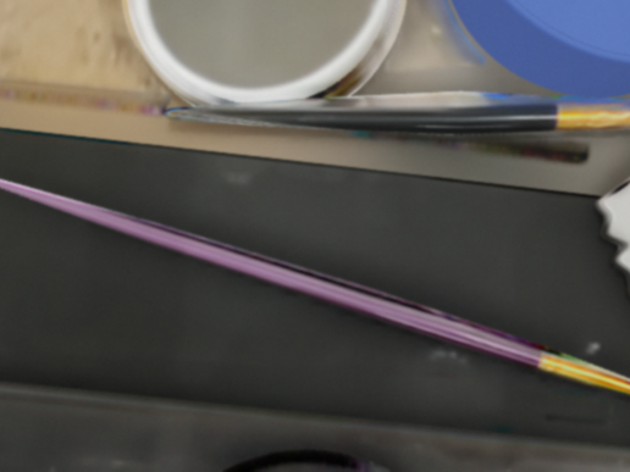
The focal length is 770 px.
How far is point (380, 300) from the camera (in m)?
0.16
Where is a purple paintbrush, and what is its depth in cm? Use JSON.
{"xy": [382, 307], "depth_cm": 16.1}
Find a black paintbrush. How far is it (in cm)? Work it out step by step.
Position in the image: (625, 114)
Edge pixels: (427, 92), (427, 134)
Span in the image = 134 − 92 = 42 px
Physical span ≈ 1.0 cm
Distance from the camera = focal length × physical span ÷ span in the image = 770 × 1.0 ÷ 42 = 18.3 cm
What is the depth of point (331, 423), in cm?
16.0
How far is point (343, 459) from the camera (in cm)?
14.6
